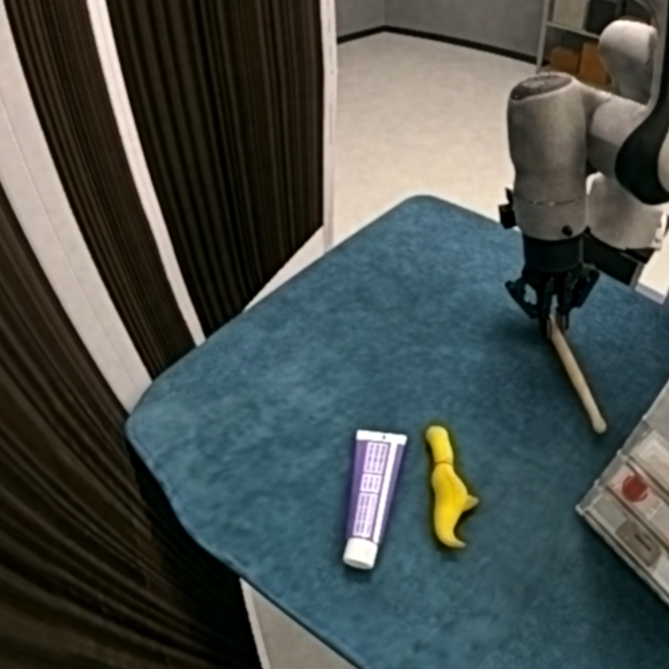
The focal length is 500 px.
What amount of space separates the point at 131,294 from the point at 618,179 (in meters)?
0.670

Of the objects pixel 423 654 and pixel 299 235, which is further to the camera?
pixel 299 235

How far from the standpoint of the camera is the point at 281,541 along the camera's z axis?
49.7 centimetres

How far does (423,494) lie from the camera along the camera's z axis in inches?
20.52

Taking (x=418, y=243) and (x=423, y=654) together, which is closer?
(x=423, y=654)

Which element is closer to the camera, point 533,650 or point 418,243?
point 533,650

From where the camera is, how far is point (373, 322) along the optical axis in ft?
2.317

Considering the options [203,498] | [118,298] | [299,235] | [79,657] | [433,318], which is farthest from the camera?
[299,235]

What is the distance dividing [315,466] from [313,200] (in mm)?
1007

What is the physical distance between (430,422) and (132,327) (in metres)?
0.433

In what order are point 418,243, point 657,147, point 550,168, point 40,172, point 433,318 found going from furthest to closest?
point 418,243 > point 433,318 > point 550,168 > point 40,172 > point 657,147

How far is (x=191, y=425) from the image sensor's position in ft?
1.992

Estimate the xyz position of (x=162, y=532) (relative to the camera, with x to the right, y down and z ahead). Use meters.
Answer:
(-0.245, 0.272, 0.633)

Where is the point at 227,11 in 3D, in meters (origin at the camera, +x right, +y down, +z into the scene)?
(-0.239, -0.680, 0.889)

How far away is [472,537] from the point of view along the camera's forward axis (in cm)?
48.1

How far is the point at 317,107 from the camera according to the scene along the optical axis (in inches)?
48.16

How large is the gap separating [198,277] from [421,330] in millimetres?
726

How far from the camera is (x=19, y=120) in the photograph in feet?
1.223

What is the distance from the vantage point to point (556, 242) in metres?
0.526

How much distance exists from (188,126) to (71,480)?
2.693ft

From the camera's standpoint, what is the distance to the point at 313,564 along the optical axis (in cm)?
47.7

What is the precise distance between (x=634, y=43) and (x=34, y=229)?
0.847 m

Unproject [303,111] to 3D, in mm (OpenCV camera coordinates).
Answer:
(-87, -573, 1198)
